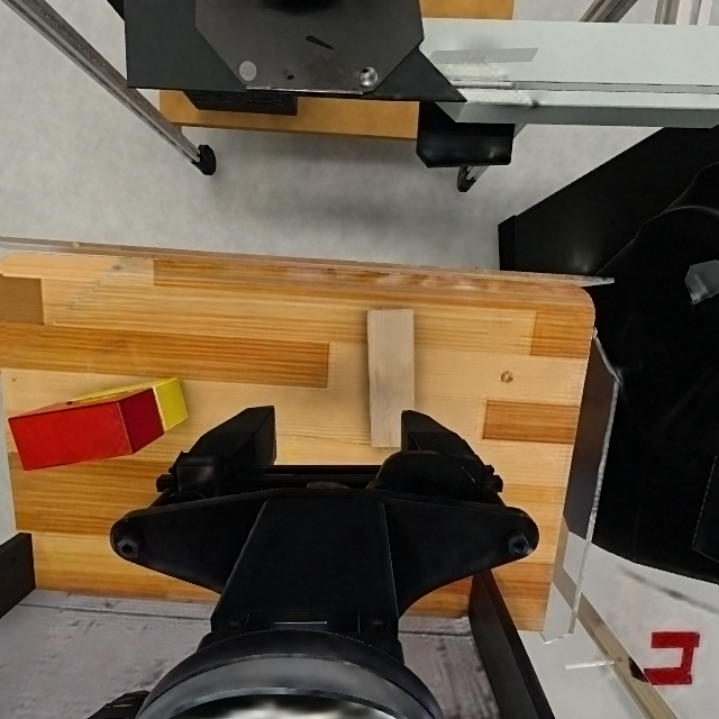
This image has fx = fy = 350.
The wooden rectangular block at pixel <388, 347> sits twenty-two centimetres from the camera.
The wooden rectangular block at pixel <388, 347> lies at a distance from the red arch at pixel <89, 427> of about seventeen centimetres.
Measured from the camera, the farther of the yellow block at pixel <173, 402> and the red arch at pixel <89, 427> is the yellow block.
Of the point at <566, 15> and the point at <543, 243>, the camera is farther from the point at <566, 15>.
